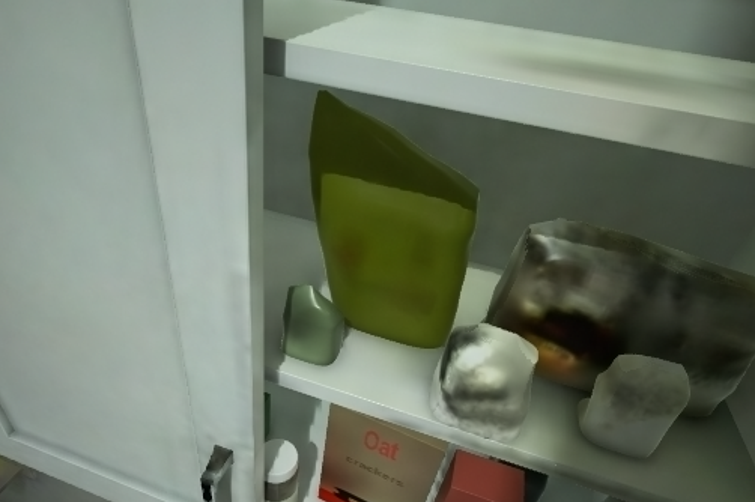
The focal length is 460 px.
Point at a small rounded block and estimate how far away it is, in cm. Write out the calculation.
Pixel: (322, 346)
Endpoints: (282, 318), (342, 330)
Span in the image = √((342 − 282)² + (330 − 318)²) = 61 px
True span ≈ 5.1 cm
Depth = focal length × true span ÷ span in the image = 460 × 5.1 ÷ 61 = 38.5 cm
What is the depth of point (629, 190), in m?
0.46
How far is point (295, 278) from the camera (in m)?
0.49
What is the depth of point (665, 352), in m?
0.36
